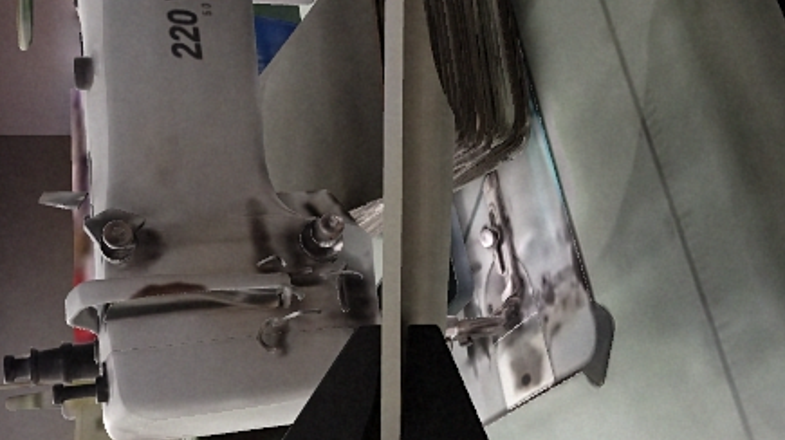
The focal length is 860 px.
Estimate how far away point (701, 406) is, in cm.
35.9
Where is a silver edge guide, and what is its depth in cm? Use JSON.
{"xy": [513, 287], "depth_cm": 49.8}
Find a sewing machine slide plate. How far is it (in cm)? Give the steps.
Position in the image: (533, 363)
Endpoints: (514, 328), (531, 396)
Size in the image = sqrt((531 - 514)**2 + (396 - 328)**2) = 70 px
Physical size ~ 4.1 cm
Distance = focal length * physical size / size in the image = 860 * 4.1 / 70 = 50.4 cm
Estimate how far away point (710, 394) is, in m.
0.354
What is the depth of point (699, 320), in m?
0.358
